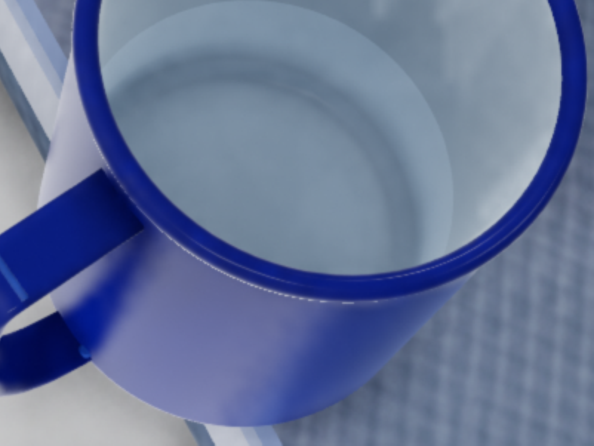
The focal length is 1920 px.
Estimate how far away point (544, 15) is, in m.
0.278
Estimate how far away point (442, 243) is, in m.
0.326
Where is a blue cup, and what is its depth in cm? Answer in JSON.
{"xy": [289, 70], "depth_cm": 35.4}
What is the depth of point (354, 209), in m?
0.350
